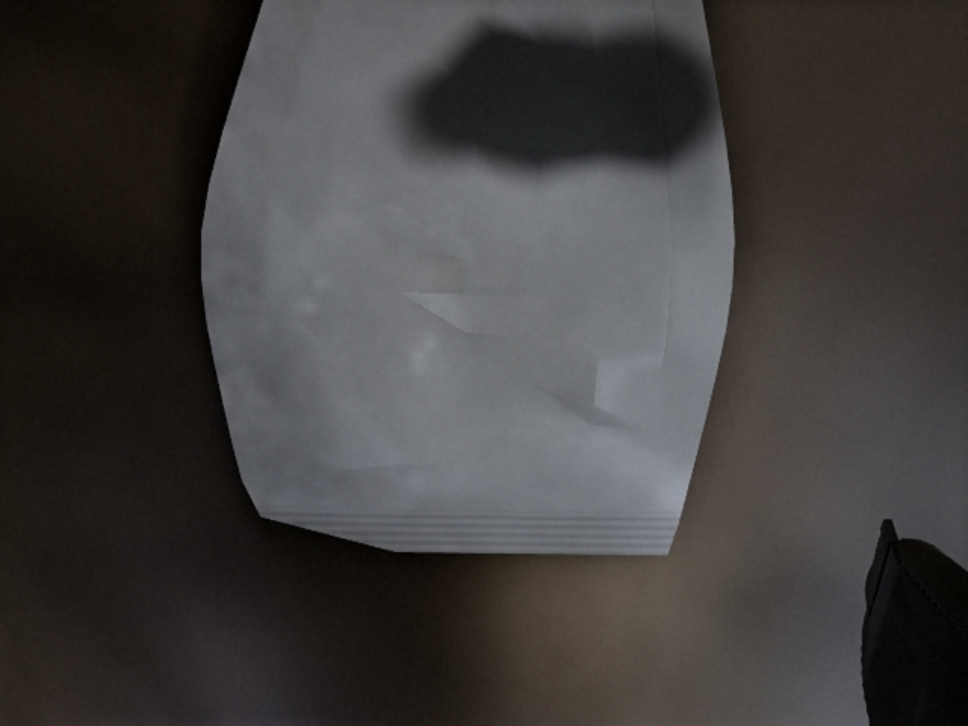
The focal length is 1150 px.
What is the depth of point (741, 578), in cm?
17.1
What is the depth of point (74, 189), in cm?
13.5
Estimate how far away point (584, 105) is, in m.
0.12
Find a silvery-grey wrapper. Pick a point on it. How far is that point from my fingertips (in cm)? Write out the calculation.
Where the fingertips would meet: at (403, 583), depth ~ 11.6 cm
Silvery-grey wrapper: at (551, 316), depth ~ 13.2 cm
Forward = object depth - fingertip depth = 13.2 - 11.6 = 1.6 cm
Right of the fingertips ~ 1.6 cm
Down from the fingertips ~ -2.7 cm
Total distance = sqrt(forward**2 + right**2 + down**2) = sqrt(1.6**2 + 1.6**2 + (-2.7)**2) = 3.5 cm
